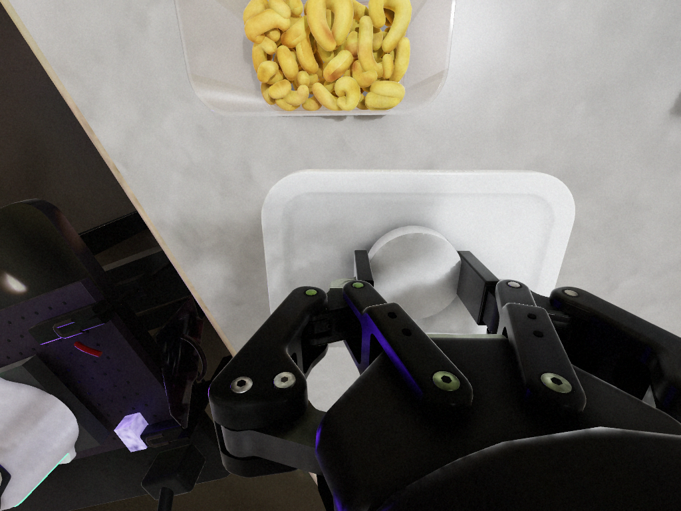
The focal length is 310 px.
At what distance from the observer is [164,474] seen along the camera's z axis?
52.1cm

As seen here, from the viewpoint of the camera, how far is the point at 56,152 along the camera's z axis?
1112mm

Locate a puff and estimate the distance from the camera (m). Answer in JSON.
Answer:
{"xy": [320, 21], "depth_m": 0.253}

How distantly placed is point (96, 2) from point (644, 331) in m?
0.475

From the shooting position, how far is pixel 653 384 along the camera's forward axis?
8.6 cm

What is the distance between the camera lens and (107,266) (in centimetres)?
110.1

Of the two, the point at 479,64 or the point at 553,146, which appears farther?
the point at 553,146

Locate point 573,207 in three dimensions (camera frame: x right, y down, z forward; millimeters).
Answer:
(116, -24, 156)

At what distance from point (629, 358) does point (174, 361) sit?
1.818 ft

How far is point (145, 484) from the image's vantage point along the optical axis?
52.4 cm

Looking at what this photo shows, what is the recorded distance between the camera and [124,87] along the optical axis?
334 mm

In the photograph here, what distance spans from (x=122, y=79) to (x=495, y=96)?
1.277ft

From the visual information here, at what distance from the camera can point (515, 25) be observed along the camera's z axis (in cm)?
29.9

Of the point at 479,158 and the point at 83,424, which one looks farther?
the point at 83,424

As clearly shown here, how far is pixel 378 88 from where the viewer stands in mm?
283

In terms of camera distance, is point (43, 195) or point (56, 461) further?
point (43, 195)

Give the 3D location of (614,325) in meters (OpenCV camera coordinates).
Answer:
(0.087, 0.022, 0.100)

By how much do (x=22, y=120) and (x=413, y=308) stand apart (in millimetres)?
1523
